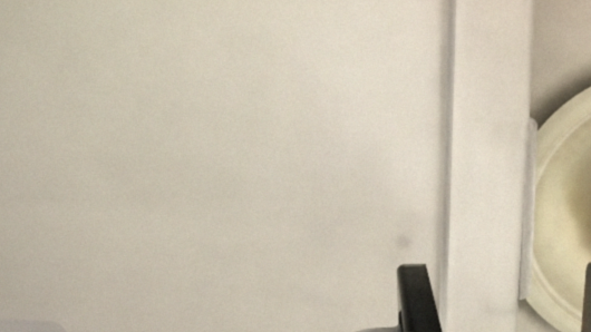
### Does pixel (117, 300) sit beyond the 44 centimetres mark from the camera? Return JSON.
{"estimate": false}

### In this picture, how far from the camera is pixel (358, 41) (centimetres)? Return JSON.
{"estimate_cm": 21.0}

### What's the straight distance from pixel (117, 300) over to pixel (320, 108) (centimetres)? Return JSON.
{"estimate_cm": 9.0}

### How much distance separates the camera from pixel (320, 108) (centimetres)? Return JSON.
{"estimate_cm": 21.6}

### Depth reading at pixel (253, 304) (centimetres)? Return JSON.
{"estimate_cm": 23.4}

